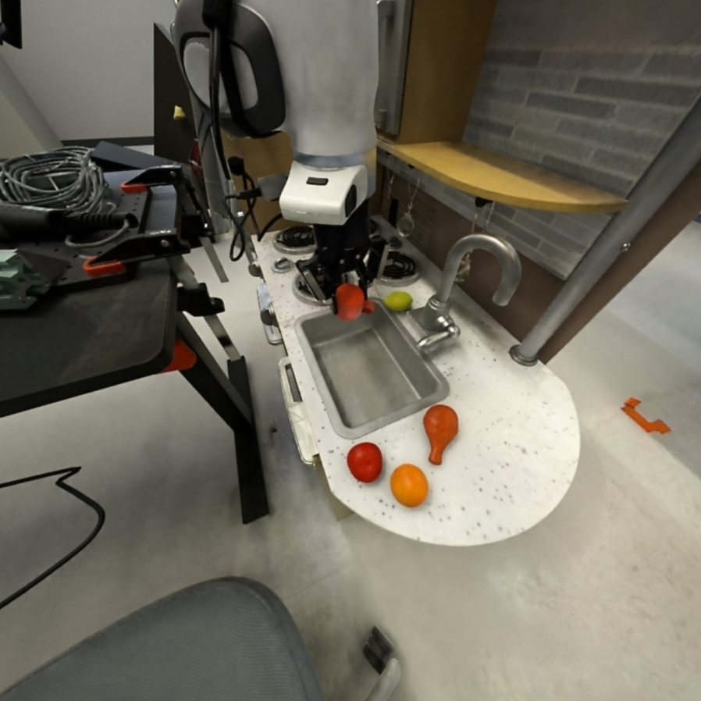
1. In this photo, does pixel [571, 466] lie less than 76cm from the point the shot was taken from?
Yes.
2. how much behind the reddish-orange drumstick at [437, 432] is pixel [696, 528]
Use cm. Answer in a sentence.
With the reddish-orange drumstick at [437, 432] set to zero depth, pixel [696, 528] sits at 40cm.
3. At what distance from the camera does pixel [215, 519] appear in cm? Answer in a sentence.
Pixel [215, 519] lies at roughly 79cm from the camera.
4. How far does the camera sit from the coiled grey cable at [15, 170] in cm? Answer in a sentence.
The camera sees the coiled grey cable at [15, 170] at a depth of 38cm.
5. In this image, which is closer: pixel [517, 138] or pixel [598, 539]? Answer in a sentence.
Comparing how far pixel [517, 138] and pixel [598, 539] are from the camera, the nearer is pixel [517, 138].
